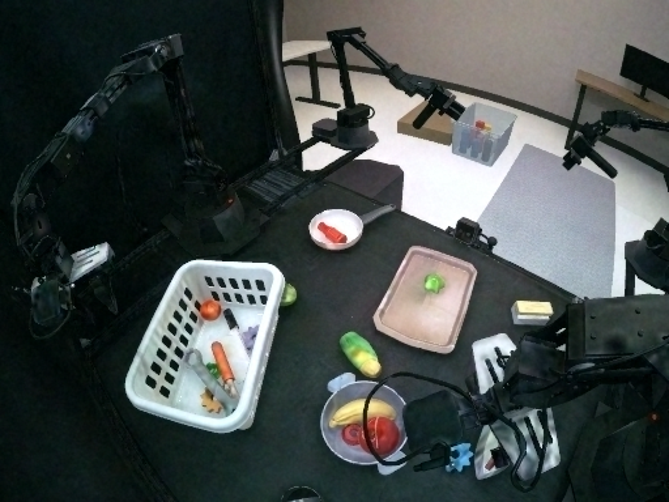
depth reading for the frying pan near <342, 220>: 74.3 cm
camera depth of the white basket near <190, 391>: 47.1 cm
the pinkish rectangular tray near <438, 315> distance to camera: 54.6 cm
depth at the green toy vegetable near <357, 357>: 47.5 cm
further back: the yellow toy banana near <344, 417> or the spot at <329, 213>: The spot at <329, 213>
